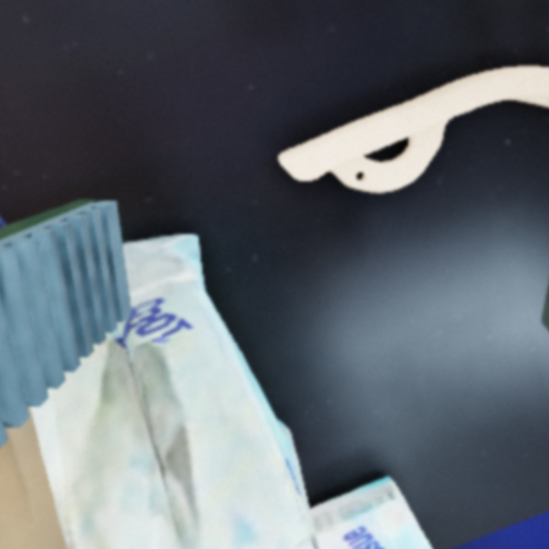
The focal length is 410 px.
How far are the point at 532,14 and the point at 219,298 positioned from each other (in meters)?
0.16

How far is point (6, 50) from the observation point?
5.62 inches

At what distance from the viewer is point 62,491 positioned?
0.14m

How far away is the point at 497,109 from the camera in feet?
0.47

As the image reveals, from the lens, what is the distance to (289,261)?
0.562 feet

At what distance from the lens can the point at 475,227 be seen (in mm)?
162

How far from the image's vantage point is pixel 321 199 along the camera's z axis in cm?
16.0

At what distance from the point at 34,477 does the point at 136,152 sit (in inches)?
4.88

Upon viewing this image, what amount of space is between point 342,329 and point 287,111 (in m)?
0.10

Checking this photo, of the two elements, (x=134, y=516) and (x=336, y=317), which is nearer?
(x=134, y=516)

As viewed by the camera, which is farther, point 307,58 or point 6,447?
point 6,447

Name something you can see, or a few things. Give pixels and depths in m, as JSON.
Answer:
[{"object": "light blue tissue pack", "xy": [201, 428], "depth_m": 0.146}, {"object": "small tissue packet", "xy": [384, 544], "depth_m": 0.210}]

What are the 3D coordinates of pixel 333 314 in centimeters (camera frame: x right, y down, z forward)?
(2.8, 1.6, 18.1)

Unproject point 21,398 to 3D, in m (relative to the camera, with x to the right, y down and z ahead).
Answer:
(-0.034, 0.016, 0.064)

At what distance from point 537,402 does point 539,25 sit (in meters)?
0.17

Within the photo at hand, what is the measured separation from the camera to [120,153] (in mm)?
156

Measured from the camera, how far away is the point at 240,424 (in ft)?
0.48

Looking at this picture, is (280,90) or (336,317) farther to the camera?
(336,317)
